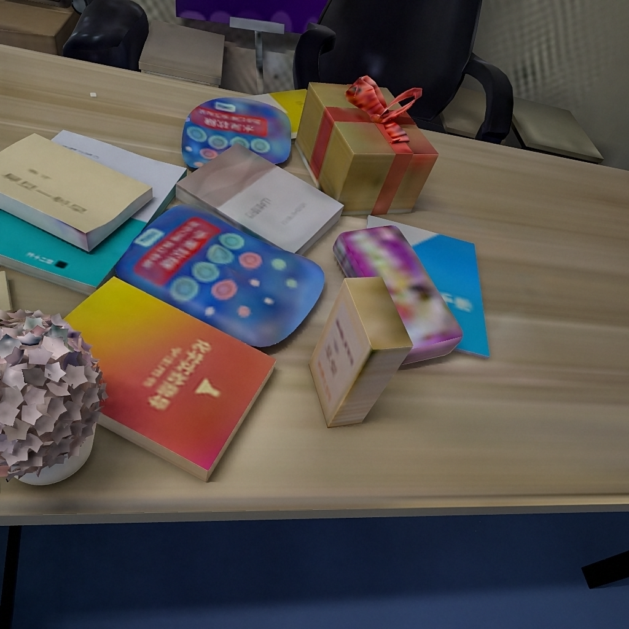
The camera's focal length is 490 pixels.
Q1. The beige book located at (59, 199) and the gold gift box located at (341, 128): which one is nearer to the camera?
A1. The beige book, by the look of it.

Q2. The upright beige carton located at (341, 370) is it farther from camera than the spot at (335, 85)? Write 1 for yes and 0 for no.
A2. 0

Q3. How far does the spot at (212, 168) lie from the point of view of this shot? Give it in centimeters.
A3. That's 76.4 cm.

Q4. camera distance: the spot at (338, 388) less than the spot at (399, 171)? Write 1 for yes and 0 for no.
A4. 1

